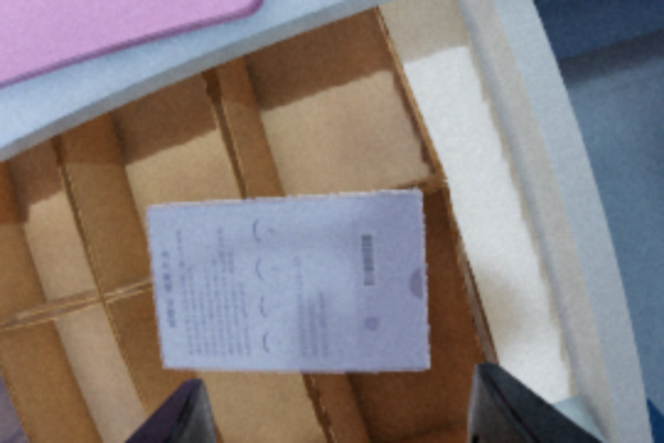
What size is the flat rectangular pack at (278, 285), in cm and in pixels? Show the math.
True span ≈ 15.5 cm
Opposite edges: (152, 292), (425, 279)
Span in pixels = √((425 − 152)² + (292 − 279)²) = 273 px
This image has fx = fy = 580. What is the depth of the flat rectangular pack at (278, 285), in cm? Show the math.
Depth = focal length × true span / span in pixels = 580 × 15.5 / 273 = 32.9 cm
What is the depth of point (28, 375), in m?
0.38
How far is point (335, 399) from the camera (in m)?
0.35
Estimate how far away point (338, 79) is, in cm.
39.0
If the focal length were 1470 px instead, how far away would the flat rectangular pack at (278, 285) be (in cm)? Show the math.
Depth = focal length × true span / span in pixels = 1470 × 15.5 / 273 = 83.5 cm
